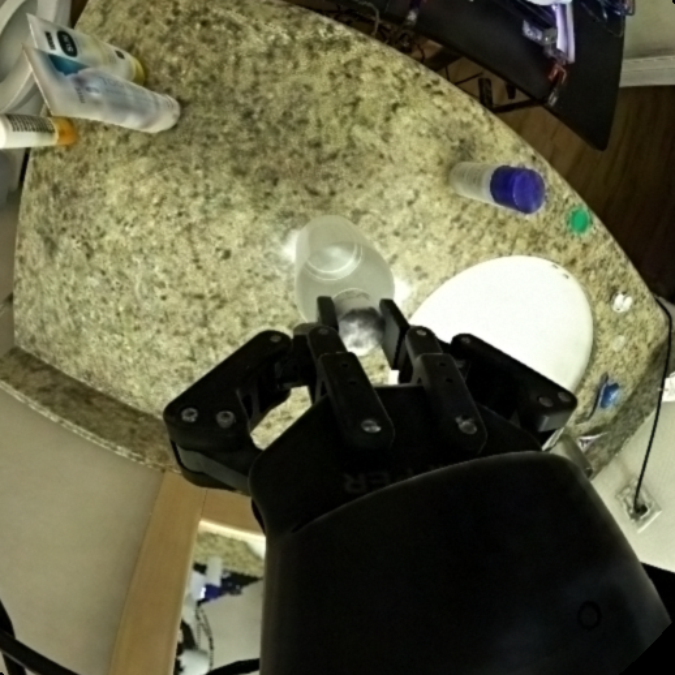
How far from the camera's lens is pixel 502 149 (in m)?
0.294

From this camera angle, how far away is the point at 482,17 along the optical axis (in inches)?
10.91

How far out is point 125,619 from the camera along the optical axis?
18.5 cm

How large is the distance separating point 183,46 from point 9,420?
501 mm

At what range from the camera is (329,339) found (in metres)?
0.121

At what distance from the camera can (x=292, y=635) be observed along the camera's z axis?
0.032 m

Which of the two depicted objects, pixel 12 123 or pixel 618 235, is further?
pixel 618 235

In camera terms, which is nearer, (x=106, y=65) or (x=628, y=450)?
(x=106, y=65)

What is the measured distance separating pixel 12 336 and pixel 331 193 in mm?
562

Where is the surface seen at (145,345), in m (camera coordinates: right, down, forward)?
(-0.241, 0.014, 0.364)

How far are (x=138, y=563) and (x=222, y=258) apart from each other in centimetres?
34.7

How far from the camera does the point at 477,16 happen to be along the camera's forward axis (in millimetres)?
277

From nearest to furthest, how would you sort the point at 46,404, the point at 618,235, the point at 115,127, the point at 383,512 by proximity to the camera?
the point at 383,512 → the point at 115,127 → the point at 46,404 → the point at 618,235

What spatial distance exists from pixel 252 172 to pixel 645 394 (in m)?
0.881

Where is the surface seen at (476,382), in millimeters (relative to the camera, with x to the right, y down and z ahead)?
(60, 20, 133)

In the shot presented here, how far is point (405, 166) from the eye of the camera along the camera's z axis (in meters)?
0.298

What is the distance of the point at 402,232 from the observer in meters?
0.332
